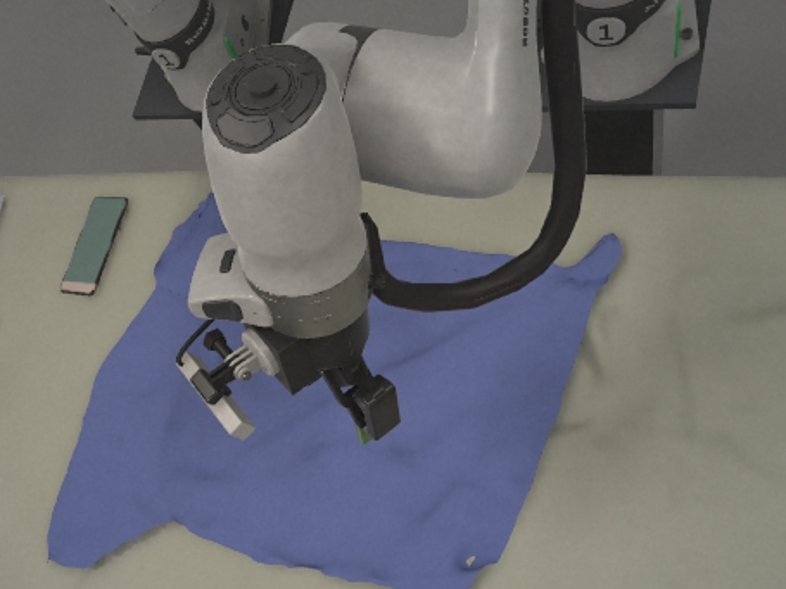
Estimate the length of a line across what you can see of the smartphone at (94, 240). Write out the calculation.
Physical size ≈ 17.3 cm
Opposite edges: (75, 295), (111, 196)
Size in the image = √((111 - 75)² + (295 - 196)²) = 105 px
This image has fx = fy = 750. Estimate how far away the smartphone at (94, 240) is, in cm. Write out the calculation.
Depth = focal length · physical size / size in the image = 750 · 17.3 / 105 = 123.6 cm
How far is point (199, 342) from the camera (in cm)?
107.8
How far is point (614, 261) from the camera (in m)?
0.88
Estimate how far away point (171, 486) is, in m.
1.02
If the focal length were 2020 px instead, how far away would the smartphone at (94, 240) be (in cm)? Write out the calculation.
Depth = focal length · physical size / size in the image = 2020 · 17.3 / 105 = 332.8 cm
